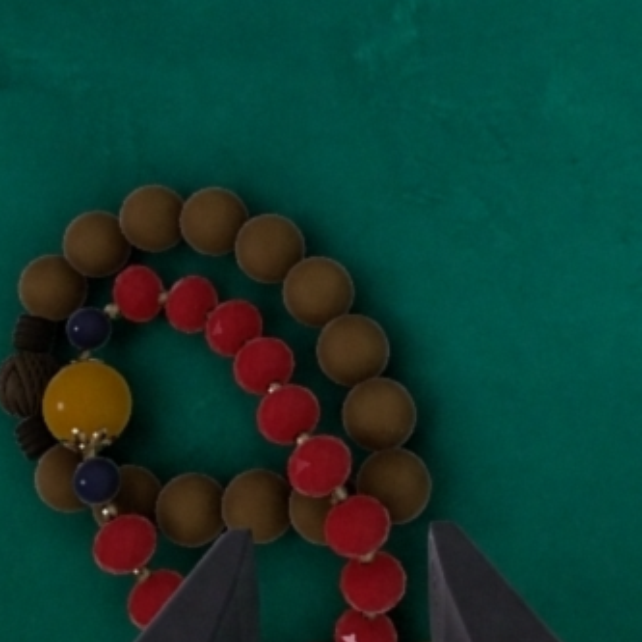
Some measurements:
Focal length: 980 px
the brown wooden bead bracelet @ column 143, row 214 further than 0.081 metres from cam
Yes
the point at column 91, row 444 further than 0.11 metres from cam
Yes
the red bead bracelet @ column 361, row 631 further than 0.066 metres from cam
Yes
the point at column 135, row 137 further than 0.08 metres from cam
Yes
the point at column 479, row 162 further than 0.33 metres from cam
No
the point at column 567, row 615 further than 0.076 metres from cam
Yes
